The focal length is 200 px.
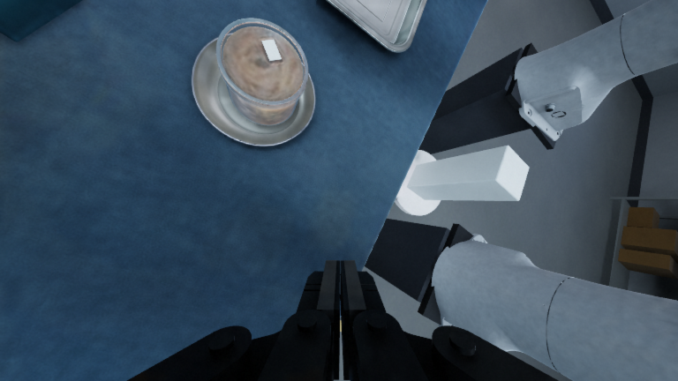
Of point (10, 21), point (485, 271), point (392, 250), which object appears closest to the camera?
point (10, 21)

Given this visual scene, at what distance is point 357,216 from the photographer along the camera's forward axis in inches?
11.59

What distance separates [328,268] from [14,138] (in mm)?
306

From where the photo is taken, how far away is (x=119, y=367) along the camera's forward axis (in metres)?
0.192

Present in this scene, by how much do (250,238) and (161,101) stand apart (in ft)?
0.584

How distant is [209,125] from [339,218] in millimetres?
198

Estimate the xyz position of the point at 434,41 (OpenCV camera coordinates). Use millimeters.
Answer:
(180, -279, 368)

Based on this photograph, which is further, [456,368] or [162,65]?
[162,65]

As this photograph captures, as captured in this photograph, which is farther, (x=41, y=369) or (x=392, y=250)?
(x=392, y=250)

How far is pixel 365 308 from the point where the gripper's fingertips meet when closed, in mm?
32

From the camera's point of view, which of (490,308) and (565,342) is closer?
(565,342)

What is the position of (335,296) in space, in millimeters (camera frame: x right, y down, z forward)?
(-1, 34, 63)

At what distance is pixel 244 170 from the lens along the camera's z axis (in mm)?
240

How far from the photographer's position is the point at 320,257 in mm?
271

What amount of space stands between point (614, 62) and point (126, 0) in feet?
2.342

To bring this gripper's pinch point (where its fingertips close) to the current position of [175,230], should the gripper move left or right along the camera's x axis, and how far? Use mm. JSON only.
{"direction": "left", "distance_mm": 178}

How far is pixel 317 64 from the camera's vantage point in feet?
0.918

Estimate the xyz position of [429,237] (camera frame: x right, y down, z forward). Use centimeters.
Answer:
(17.8, 9.3, 38.5)

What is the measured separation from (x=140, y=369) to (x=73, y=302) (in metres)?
0.092

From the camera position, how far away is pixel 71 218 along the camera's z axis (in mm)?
184

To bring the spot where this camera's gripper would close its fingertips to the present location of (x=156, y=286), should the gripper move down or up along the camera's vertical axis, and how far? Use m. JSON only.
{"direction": "down", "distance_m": 0.057}

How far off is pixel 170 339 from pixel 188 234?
0.365ft

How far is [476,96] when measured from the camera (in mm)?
518

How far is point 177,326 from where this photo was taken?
0.210 metres

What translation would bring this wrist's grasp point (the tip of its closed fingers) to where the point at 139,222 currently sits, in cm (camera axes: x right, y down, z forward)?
(-20.6, -1.0, 11.4)

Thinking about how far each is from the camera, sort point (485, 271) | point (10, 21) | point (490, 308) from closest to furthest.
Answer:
point (10, 21) → point (490, 308) → point (485, 271)

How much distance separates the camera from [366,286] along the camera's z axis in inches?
3.00
